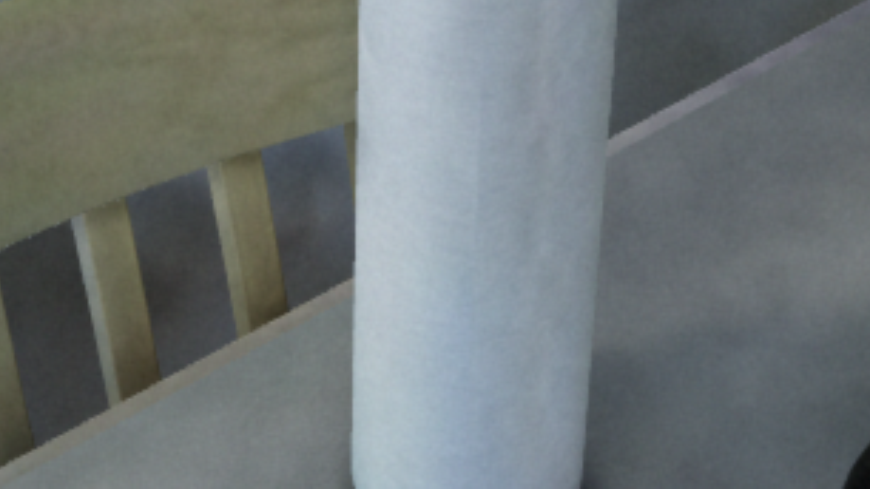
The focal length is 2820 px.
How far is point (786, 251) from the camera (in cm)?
113.0
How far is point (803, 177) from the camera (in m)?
1.17
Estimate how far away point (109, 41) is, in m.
1.08
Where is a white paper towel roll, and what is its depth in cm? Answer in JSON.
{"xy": [501, 379], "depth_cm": 95.2}
